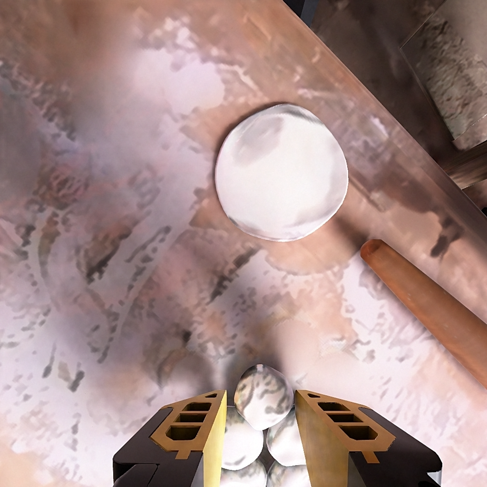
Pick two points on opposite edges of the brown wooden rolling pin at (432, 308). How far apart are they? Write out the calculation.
Actual size ~ 1.9 cm
Edge pixels: (420, 321), (448, 293)
Apparent size = sqrt((448 - 420)**2 + (321 - 293)**2) = 40 px
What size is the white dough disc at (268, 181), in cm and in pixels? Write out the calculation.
Actual size ~ 6.9 cm
Edge pixels: (225, 212), (333, 136)
Apparent size = sqrt((333 - 225)**2 + (212 - 136)**2) = 132 px
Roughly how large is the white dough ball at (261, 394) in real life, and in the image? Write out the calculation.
Actual size ~ 3.0 cm
Edge pixels: (242, 374), (283, 417)
Apparent size = sqrt((283 - 242)**2 + (417 - 374)**2) = 59 px
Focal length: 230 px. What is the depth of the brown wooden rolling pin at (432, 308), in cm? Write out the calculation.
Depth = focal length * actual size / apparent size = 230 * 1.9 / 40 = 10.9 cm
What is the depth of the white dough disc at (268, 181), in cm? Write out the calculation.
Depth = focal length * actual size / apparent size = 230 * 6.9 / 132 = 12.0 cm
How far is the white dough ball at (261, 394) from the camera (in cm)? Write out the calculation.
Depth = focal length * actual size / apparent size = 230 * 3.0 / 59 = 11.7 cm
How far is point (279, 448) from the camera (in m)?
0.123
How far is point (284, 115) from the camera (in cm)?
12.0
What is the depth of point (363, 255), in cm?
11.5
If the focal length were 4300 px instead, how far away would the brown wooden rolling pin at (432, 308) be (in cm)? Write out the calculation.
Depth = focal length * actual size / apparent size = 4300 * 1.9 / 40 = 204.2 cm
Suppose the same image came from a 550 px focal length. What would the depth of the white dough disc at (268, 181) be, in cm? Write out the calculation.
Depth = focal length * actual size / apparent size = 550 * 6.9 / 132 = 28.8 cm
